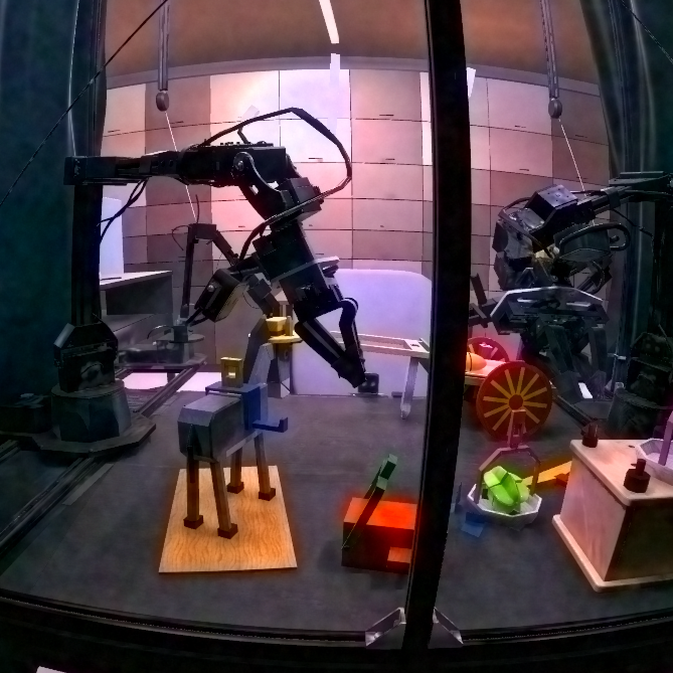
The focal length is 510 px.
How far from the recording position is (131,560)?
18.09 inches

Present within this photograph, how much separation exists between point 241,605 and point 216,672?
0.247 ft

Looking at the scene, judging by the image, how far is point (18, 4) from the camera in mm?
677

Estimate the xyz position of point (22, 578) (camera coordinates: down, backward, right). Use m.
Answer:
(0.241, -0.402, -0.316)

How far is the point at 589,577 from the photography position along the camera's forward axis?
0.44 m

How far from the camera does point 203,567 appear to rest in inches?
17.87

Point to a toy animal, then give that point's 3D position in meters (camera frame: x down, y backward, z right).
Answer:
(214,416), at (0.079, -0.488, -0.120)

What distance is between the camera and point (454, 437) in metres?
0.31

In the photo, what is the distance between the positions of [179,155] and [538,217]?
43.0 cm

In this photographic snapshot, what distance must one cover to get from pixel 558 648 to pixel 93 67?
127.6 centimetres

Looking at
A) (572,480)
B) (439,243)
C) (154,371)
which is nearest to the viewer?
(439,243)

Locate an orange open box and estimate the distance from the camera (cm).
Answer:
(372, 531), 46.3 cm

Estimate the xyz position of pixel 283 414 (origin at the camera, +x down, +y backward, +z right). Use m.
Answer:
(0.148, -0.944, -0.100)

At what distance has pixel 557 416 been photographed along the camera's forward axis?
0.96m

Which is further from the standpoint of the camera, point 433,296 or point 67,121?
point 67,121

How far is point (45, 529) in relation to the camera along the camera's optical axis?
499 mm

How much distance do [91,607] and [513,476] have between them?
0.51 m

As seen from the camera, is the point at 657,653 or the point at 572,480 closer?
the point at 657,653

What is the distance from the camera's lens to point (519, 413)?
0.57 m
